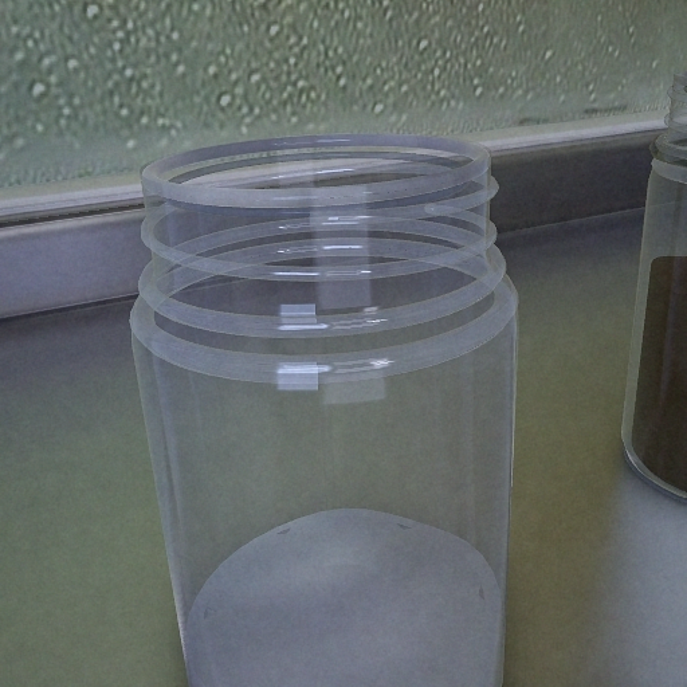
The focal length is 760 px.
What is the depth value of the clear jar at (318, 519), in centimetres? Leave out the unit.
9.0
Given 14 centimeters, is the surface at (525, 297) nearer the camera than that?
nope
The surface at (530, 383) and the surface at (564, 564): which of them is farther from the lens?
surface at (530, 383)
